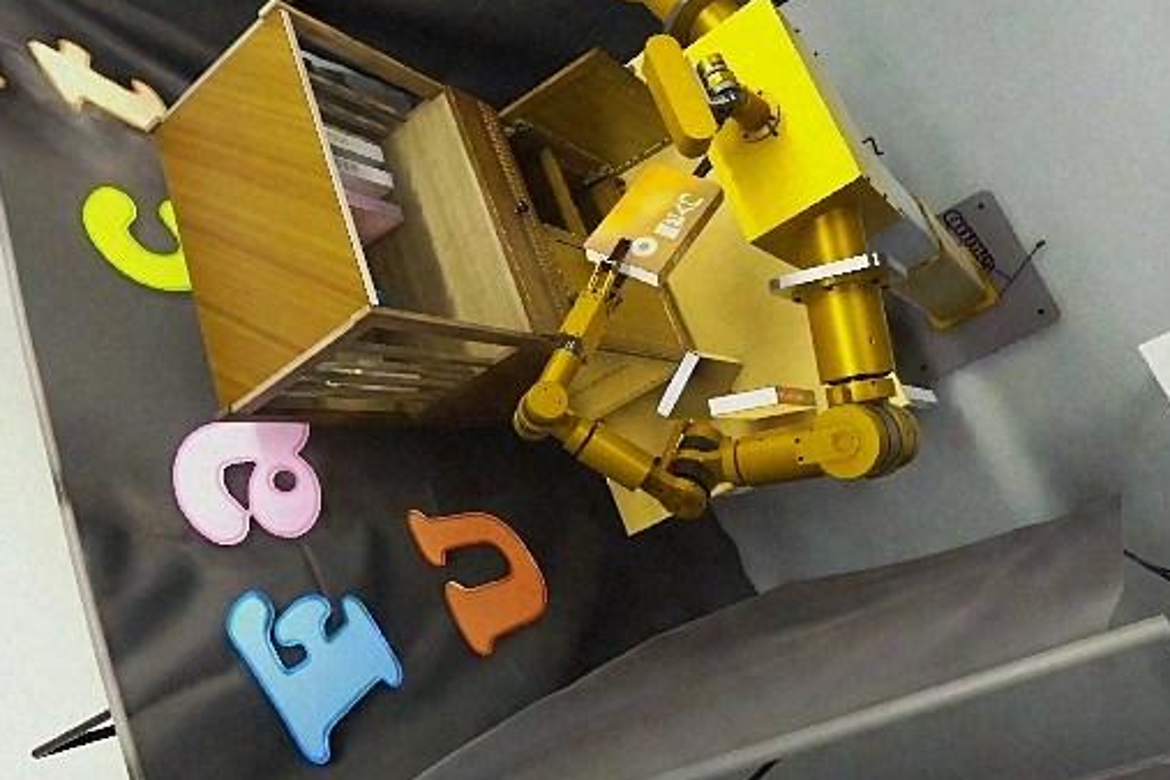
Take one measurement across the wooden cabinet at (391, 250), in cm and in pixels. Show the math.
Physical size ~ 66.9 cm
Opposite edges: (365, 424), (418, 73)
Size in pixels = sqrt((418 - 365)**2 + (424 - 73)**2) = 355 px
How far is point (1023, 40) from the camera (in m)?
2.523
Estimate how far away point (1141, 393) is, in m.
2.294
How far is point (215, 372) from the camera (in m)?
1.331
